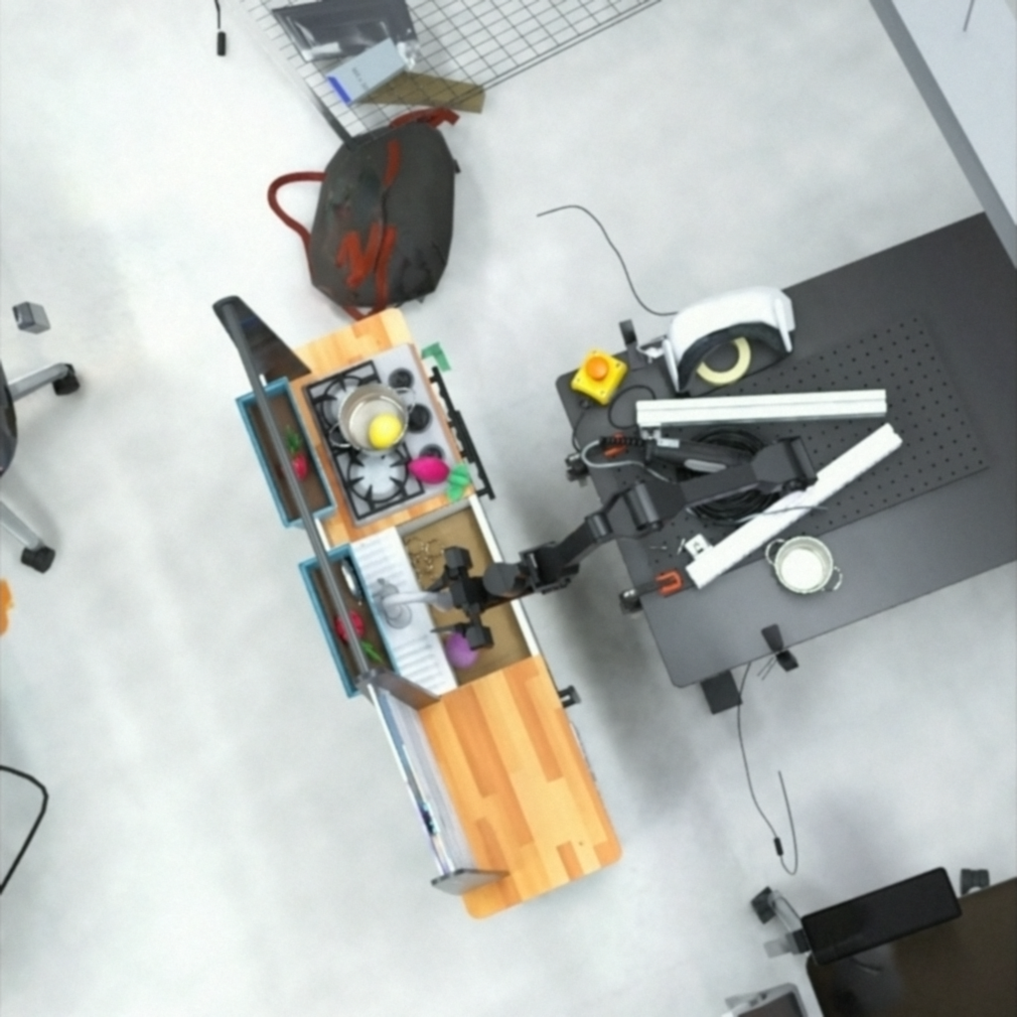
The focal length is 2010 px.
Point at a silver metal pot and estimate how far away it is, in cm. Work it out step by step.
Location: (352, 419)
Endpoints: (363, 453), (381, 383)
Span in pixels = sqrt((381 - 363)^2 + (453 - 383)^2) = 72 px
Real span: about 13.3 cm
Depth = focal length * real span / span in pixels = 2010 * 13.3 / 72 = 371.3 cm
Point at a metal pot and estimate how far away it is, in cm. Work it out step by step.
Location: (802, 570)
Endpoints: (779, 579), (828, 550)
Span in pixels = sqrt((828 - 779)^2 + (579 - 550)^2) = 57 px
Real span: about 9.7 cm
Depth = focal length * real span / span in pixels = 2010 * 9.7 / 57 = 342.1 cm
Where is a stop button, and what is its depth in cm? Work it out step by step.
Location: (595, 380)
Endpoints: (582, 407), (611, 357)
Span in pixels = sqrt((611 - 582)^2 + (407 - 357)^2) = 58 px
Real span: about 10.4 cm
Depth = focal length * real span / span in pixels = 2010 * 10.4 / 58 = 360.4 cm
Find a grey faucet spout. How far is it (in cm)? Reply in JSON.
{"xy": [391, 604], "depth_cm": 349.8}
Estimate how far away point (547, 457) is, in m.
4.323
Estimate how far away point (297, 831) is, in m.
4.219
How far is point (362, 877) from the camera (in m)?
4.187
